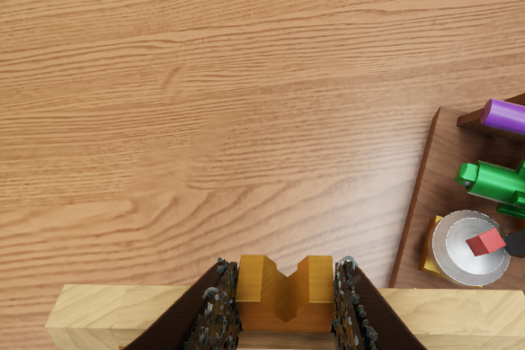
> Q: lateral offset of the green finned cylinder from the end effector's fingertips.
It's 4.6 inches to the right.
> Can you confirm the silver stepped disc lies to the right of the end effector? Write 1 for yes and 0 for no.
1
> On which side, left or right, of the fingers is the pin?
right
